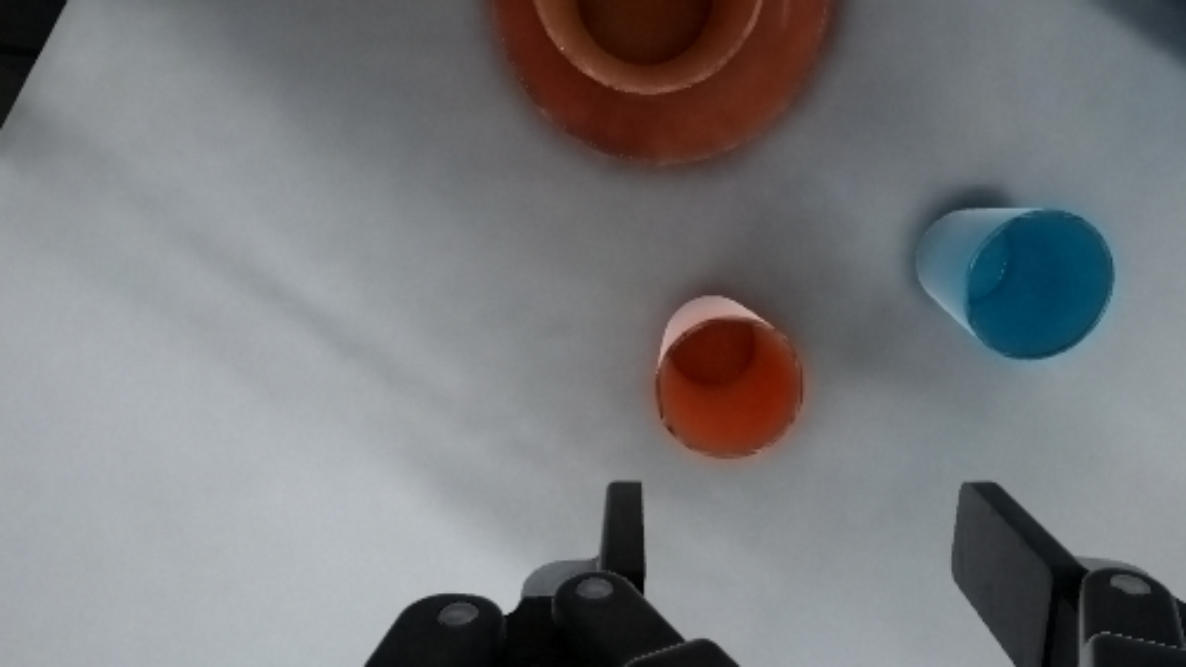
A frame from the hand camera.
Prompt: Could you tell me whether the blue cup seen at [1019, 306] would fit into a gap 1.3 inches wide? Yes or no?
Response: no

